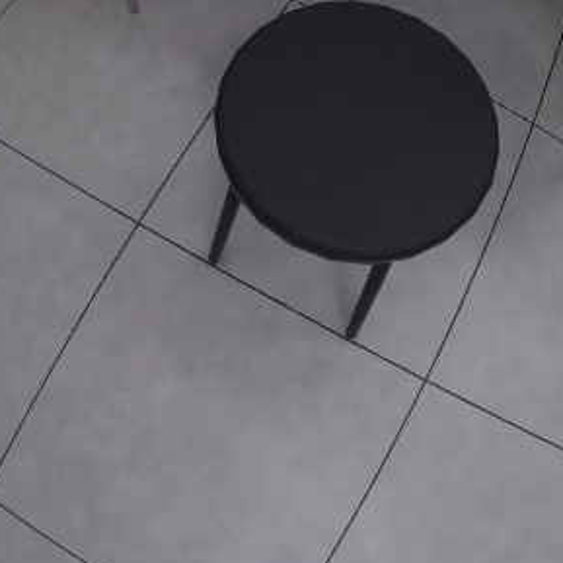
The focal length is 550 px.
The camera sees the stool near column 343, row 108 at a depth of 56 cm.
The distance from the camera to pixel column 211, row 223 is 101 cm.
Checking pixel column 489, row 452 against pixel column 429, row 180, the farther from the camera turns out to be pixel column 489, row 452.
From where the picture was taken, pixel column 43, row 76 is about 105 cm away.
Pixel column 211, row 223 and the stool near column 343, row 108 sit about 49 cm from each other.
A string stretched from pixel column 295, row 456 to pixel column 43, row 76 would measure 92 cm.
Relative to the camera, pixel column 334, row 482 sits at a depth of 93 cm.
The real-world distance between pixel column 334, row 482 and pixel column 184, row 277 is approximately 45 cm.
